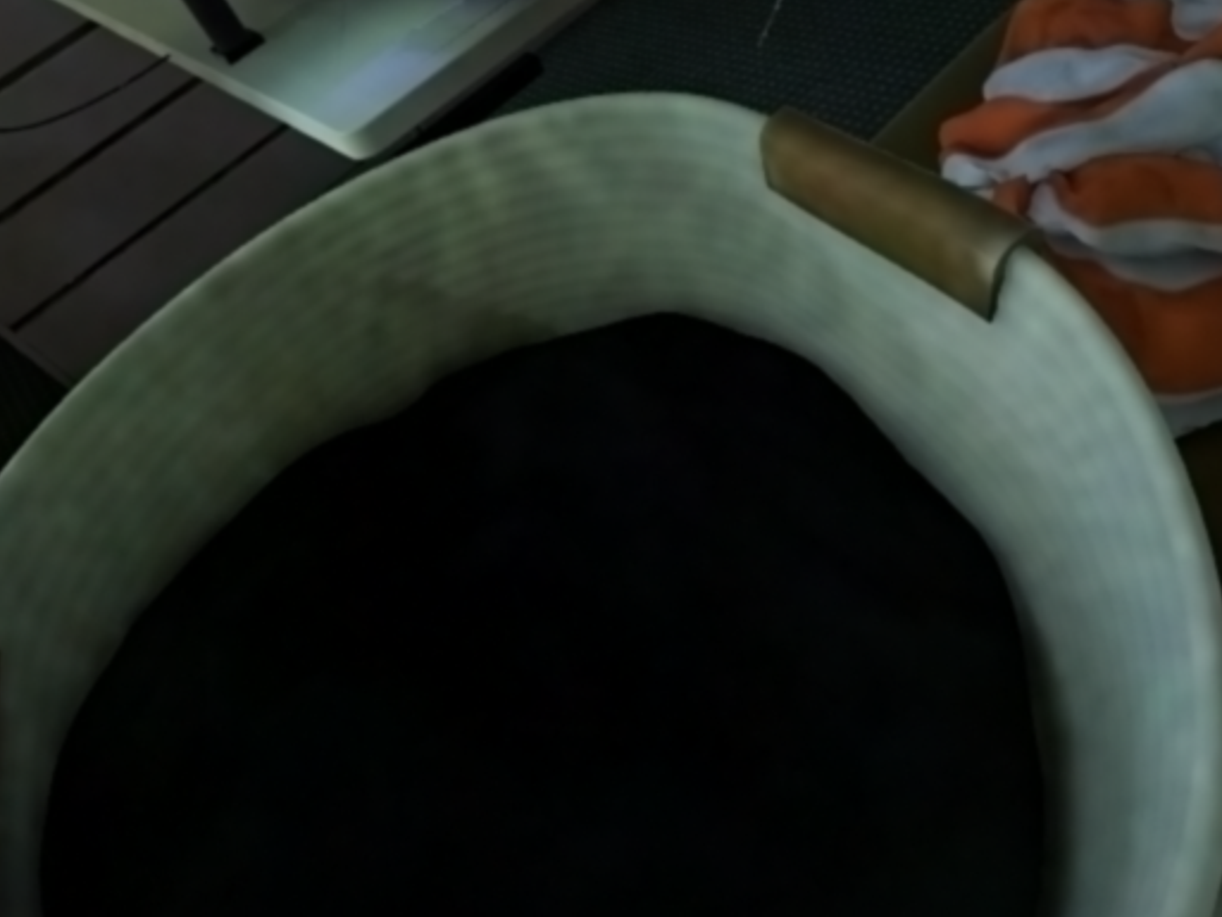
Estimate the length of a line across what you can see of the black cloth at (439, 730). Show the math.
True size ~ 36.6 cm
Edges: (69, 730), (1033, 730)
Size in the image = 1033 - 69 = 964 px
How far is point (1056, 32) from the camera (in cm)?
71.4
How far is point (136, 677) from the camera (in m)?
0.36
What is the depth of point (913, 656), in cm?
30.6
